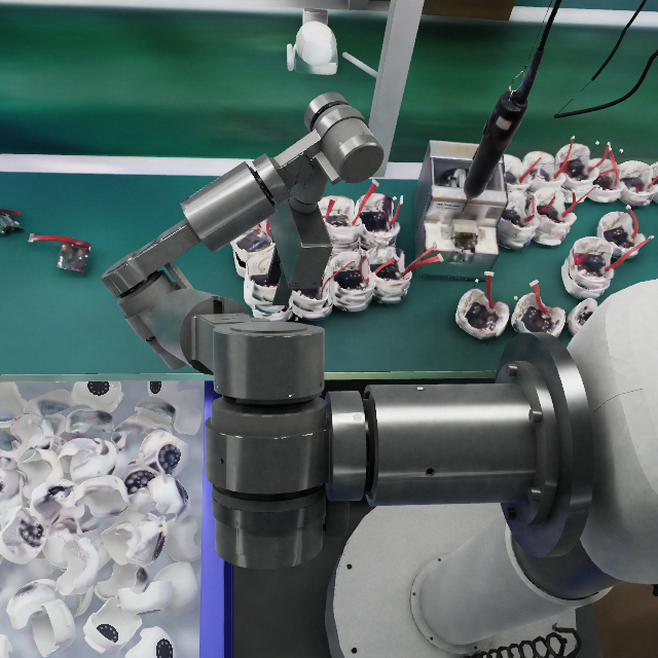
[request] What's the camera depth reading for the black cylinder seen at (497, 129) (feet)? Number only.
[reply] 3.3
[request] For the log: distance between the white housing seen at (578, 176) and the spot at pixel (430, 46) (feet)? Number only.
[reply] 1.5
[request] Which sits closer to the camera, the spot at pixel (235, 650) or the white housing seen at (578, 176), in this frame?
[reply] white housing seen at (578, 176)
